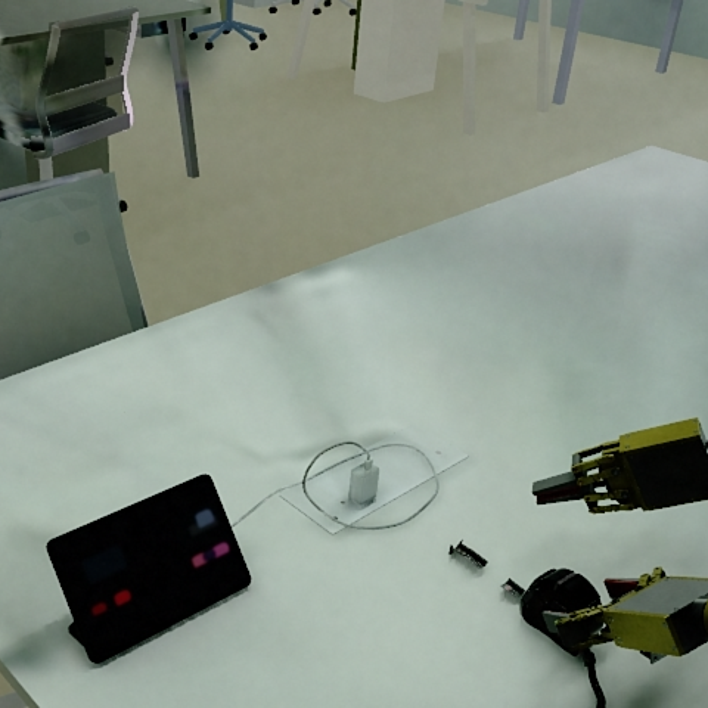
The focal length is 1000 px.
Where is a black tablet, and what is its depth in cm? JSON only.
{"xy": [130, 595], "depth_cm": 116.1}
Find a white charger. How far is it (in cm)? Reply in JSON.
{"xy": [360, 484], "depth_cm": 136.6}
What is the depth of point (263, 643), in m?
1.164
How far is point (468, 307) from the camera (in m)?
1.919
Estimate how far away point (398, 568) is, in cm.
128.1
